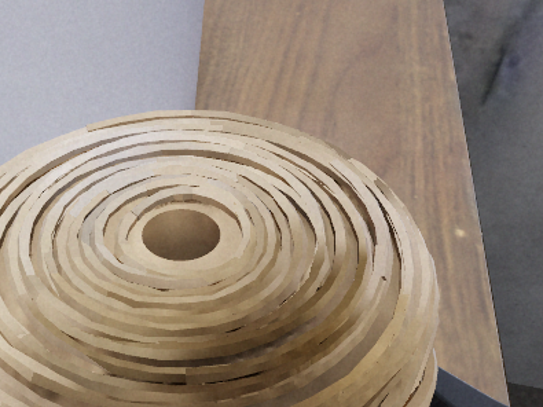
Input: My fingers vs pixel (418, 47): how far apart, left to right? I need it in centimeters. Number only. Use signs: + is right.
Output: 13.5
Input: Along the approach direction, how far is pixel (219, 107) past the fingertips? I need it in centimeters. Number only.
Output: 18.9
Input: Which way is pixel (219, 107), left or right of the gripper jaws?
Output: right
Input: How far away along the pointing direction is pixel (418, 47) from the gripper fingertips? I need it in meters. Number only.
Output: 0.240
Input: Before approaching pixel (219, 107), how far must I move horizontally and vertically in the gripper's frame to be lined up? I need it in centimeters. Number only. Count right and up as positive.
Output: (2.2, -1.0)
